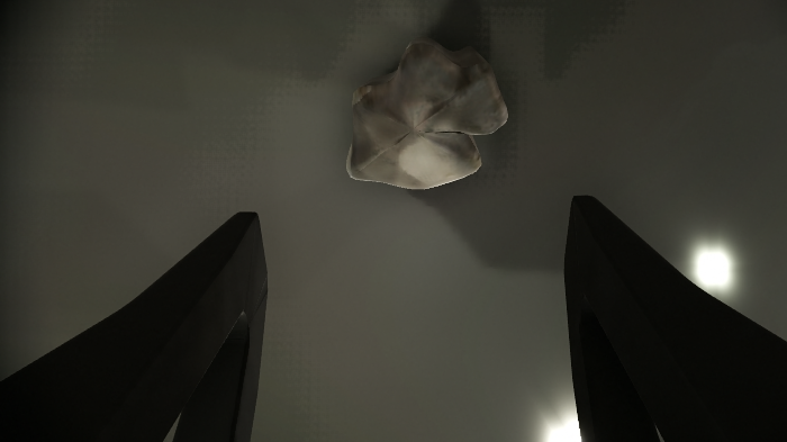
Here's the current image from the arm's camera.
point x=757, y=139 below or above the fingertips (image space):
above
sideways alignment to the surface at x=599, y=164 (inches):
1.2 to the right
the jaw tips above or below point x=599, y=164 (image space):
below
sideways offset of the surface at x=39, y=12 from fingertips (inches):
2.3 to the left
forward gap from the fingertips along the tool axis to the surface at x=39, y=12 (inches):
1.1
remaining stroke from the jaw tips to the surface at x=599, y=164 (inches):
1.0
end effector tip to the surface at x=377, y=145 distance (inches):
0.8
